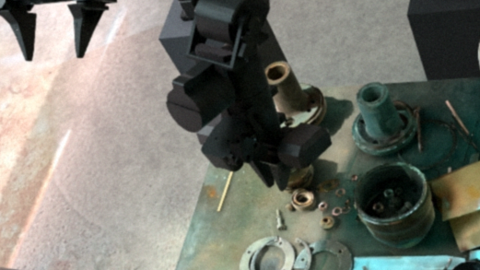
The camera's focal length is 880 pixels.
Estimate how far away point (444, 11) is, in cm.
137.6
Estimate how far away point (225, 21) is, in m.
1.001
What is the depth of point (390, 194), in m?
1.156
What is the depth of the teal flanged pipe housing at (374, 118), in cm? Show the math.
Real size ~ 9.2 cm
Endpoints: (357, 104), (406, 145)
Size in pixels = sqrt((406 - 357)**2 + (145 - 104)**2) = 64 px
Distance = focal length * real size / size in pixels = 880 * 9.2 / 64 = 126.5 cm
